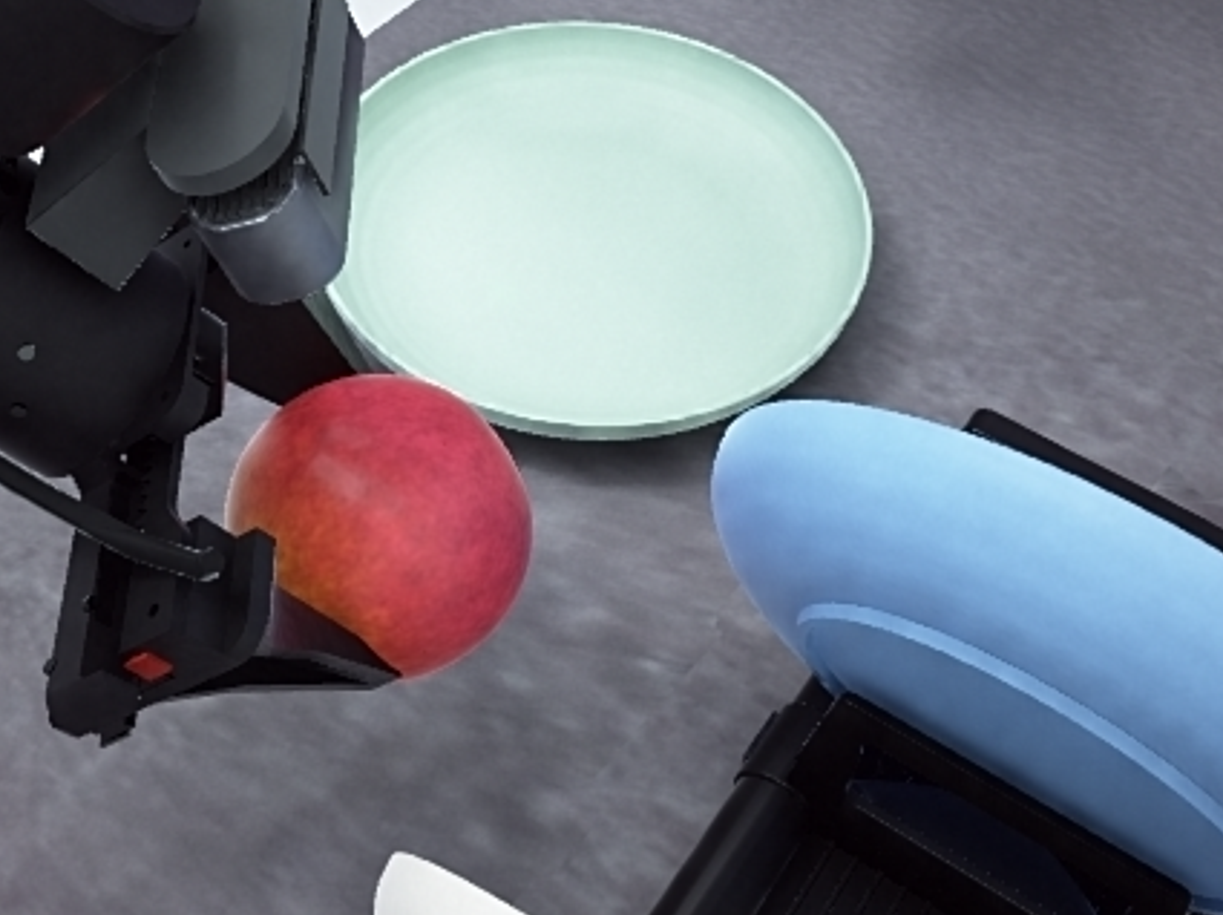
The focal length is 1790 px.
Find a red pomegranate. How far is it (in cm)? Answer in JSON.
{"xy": [389, 467], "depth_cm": 42.4}
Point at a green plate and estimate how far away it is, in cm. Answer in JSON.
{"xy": [539, 263], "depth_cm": 65.5}
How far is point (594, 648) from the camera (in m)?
0.56
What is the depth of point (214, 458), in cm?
60.2
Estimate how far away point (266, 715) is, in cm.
54.1
